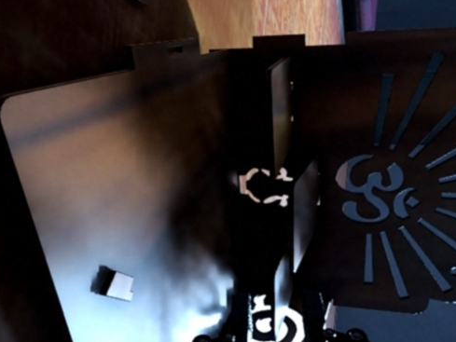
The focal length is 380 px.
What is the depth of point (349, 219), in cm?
26.6
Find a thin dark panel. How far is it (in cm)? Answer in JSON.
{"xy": [305, 218], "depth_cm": 23.4}
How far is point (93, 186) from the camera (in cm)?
13.0
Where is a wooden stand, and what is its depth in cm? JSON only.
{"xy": [117, 161], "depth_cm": 14.2}
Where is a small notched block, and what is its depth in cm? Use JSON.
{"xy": [120, 281], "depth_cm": 14.5}
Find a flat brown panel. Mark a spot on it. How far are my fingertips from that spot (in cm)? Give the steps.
Where the fingertips would meet: at (277, 311), depth ≈ 17.2 cm
Flat brown panel: at (279, 130), depth ≈ 20.5 cm
Ahead = object depth - fingertip depth = 20.5 - 17.2 = 3.3 cm
Right of the fingertips ≈ 0.3 cm
Down from the fingertips ≈ -8.8 cm
Total distance = sqrt(ahead^2 + right^2 + down^2) = sqrt(3.3^2 + 0.3^2 + (-8.8)^2) = 9.4 cm
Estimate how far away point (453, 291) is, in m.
0.272
